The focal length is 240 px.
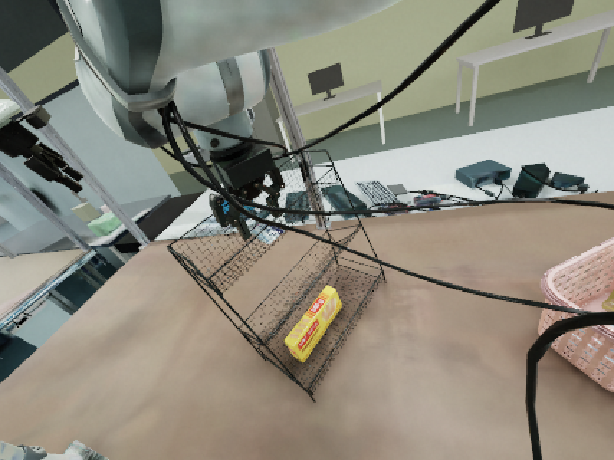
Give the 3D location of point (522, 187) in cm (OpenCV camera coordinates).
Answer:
(78.9, -15.4, 90.7)

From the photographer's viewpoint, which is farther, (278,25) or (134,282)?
(134,282)

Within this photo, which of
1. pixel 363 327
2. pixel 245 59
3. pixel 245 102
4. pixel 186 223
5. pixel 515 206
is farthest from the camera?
pixel 186 223

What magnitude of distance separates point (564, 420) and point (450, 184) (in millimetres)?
891

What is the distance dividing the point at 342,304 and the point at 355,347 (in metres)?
0.140

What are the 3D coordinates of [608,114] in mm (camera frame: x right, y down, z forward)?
(1462, -559, 1218)

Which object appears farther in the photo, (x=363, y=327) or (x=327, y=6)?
(x=363, y=327)

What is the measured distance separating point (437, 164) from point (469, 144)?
0.263 meters

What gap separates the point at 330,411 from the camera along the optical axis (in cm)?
53.6

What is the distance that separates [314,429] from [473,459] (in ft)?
0.959

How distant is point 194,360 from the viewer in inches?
28.92

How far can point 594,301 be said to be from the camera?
57.0 centimetres

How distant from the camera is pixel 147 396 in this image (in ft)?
2.238

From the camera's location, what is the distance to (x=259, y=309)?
32.39 inches

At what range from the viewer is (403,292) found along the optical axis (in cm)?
72.4

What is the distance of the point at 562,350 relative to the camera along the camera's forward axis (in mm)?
494

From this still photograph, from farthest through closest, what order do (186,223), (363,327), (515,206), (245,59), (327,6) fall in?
(186,223), (515,206), (363,327), (245,59), (327,6)

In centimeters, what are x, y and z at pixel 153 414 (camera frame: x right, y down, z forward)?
(-42.3, 50.8, 63.5)

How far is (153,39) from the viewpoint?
0.091 meters

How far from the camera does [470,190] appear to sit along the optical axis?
3.426 feet

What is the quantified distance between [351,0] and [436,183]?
1.240 metres

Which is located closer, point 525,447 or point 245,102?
point 245,102

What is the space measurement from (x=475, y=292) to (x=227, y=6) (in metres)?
0.297
